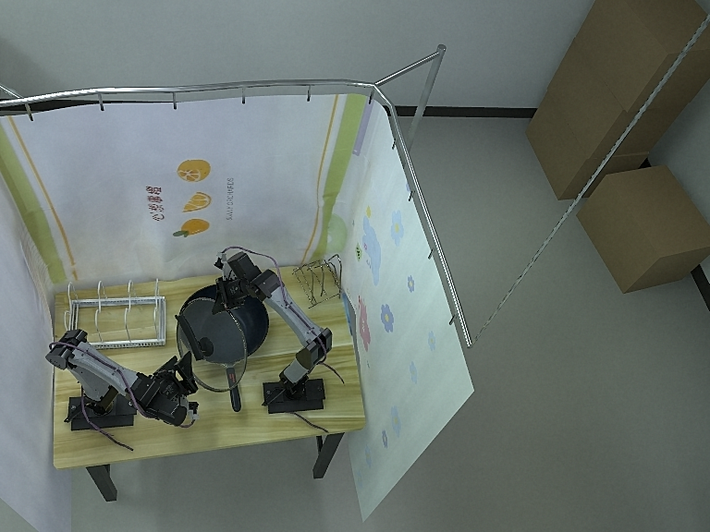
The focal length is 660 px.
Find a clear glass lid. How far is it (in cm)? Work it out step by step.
Pixel: (216, 360)
Endpoints: (190, 302), (233, 387)
Apparent span = √((233 - 190)² + (387 - 302)²) = 95 px
Physical span ≈ 30.5 cm
Depth = focal length × physical span / apparent span = 660 × 30.5 / 95 = 211.9 cm
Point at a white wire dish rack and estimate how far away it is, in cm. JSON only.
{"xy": [139, 301], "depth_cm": 234.9}
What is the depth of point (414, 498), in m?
2.889
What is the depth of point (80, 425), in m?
2.085
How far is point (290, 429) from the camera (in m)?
2.203
